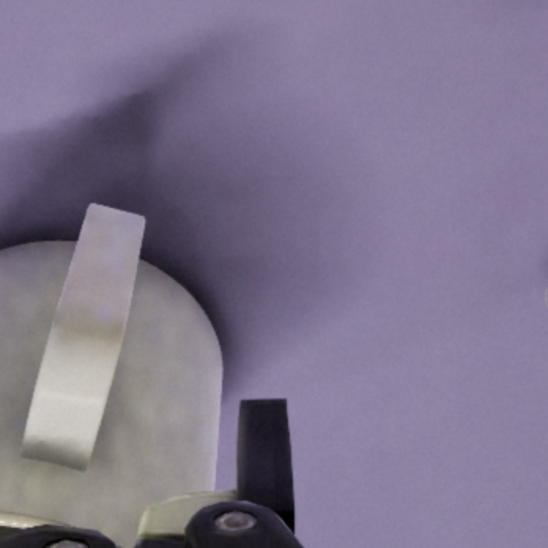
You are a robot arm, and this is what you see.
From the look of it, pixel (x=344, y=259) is 0.293 meters from the camera.
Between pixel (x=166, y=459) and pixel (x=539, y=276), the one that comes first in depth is pixel (x=166, y=459).
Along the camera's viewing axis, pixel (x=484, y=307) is 0.302 meters out.
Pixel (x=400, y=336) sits 0.307 meters from the camera.
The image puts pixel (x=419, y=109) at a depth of 0.268 meters.
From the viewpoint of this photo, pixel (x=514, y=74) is 0.262 meters away.
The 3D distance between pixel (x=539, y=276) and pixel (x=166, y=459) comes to 0.117 meters.
